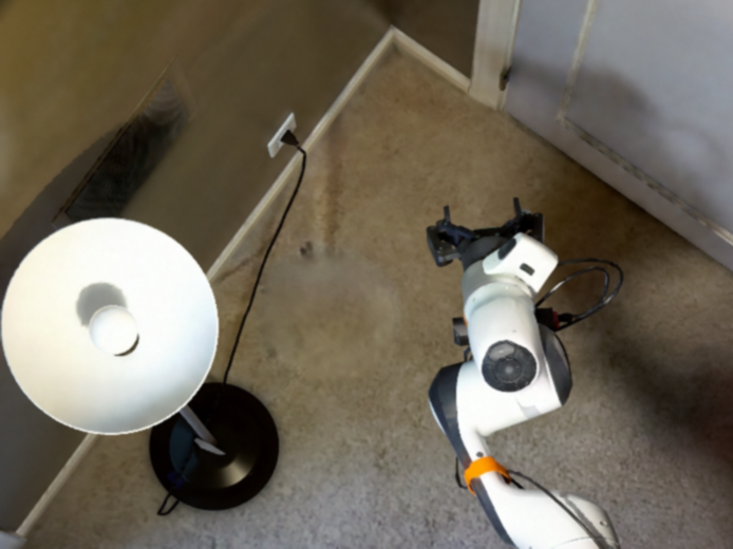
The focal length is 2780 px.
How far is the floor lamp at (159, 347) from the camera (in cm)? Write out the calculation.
Physical span: about 21.1 cm
Edge pixels: (104, 433), (206, 277)
Apparent span = sqrt((206 - 104)^2 + (433 - 277)^2) = 186 px
Distance from the camera = focal length * physical span / apparent span = 2780 * 21.1 / 186 = 315.4 cm
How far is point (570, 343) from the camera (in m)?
4.891
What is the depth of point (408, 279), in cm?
490.8
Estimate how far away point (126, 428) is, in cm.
313.7
